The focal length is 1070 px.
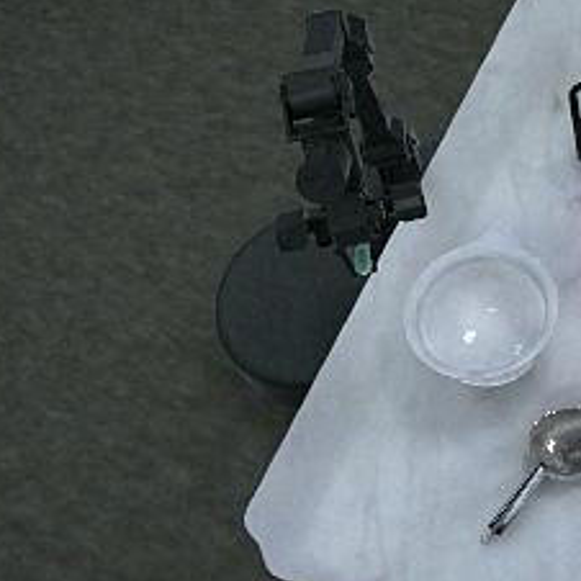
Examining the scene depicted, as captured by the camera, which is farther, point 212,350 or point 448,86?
point 448,86

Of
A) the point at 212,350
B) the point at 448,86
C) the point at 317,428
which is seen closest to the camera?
the point at 317,428

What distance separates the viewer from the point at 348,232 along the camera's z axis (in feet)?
4.06

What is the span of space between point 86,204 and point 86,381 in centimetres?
54.4

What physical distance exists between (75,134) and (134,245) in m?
0.47

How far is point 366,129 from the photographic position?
161.2cm

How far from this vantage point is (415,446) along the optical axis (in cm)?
154.7

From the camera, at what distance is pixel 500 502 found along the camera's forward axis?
1.47m

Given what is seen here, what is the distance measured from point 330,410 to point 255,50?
5.569 feet

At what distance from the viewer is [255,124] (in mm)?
2923

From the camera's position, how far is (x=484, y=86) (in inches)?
72.32

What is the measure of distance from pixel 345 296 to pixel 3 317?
1.02m

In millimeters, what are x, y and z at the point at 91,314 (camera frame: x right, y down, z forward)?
(-495, 59, 2770)

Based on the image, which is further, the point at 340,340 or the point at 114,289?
the point at 114,289

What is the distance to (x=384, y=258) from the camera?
67.88 inches

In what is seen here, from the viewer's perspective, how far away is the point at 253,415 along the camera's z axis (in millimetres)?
2477

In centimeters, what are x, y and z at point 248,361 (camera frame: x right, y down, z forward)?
(-8.7, 14.8, 229.7)
